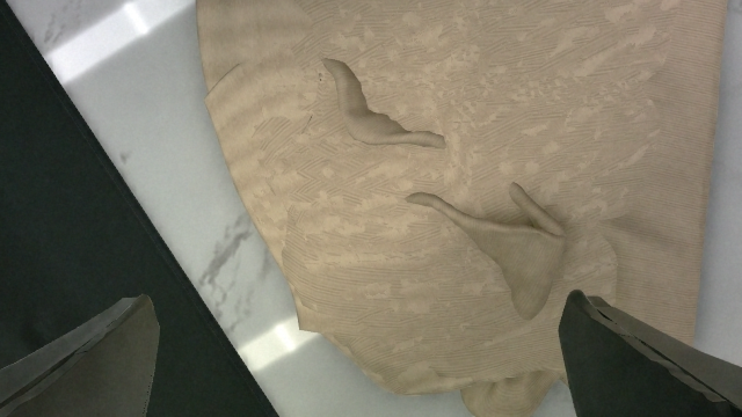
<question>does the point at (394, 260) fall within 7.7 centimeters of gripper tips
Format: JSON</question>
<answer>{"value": false}</answer>
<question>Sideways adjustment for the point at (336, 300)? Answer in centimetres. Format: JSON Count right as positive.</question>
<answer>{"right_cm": -0.9}</answer>
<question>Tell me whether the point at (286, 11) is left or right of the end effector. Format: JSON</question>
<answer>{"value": "left"}</answer>
